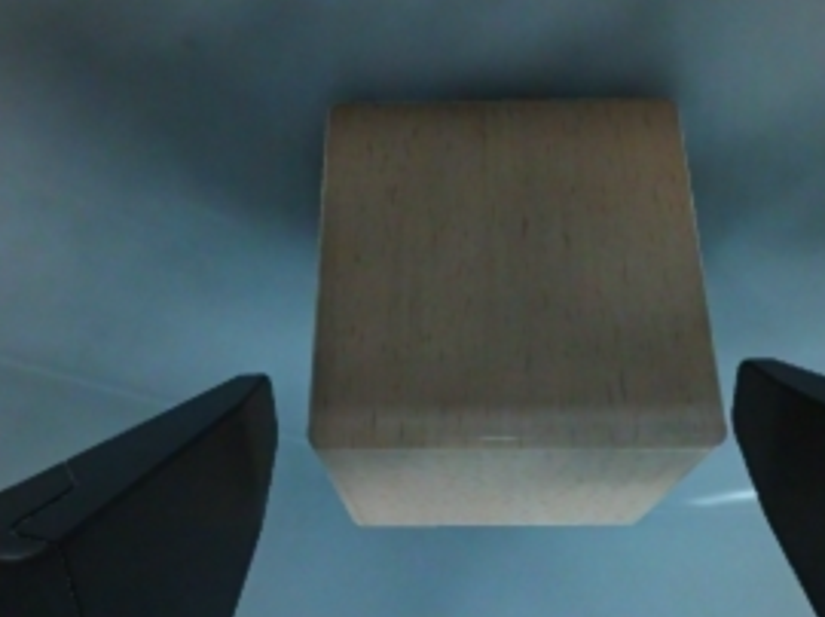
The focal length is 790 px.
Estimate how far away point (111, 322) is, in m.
0.141
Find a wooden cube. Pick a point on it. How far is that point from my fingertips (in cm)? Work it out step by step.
Where the fingertips would meet: at (503, 403), depth ≈ 11.0 cm
Wooden cube: at (554, 285), depth ≈ 8.9 cm
Ahead = object depth − fingertip depth = 8.9 − 11.0 = -2.1 cm
Right of the fingertips ≈ 0.4 cm
Down from the fingertips ≈ -1.4 cm
Distance = √(ahead² + right² + down²) = √((-2.1)² + 0.4² + (-1.4)²) = 2.6 cm
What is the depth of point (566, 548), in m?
0.236
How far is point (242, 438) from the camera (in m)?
0.094
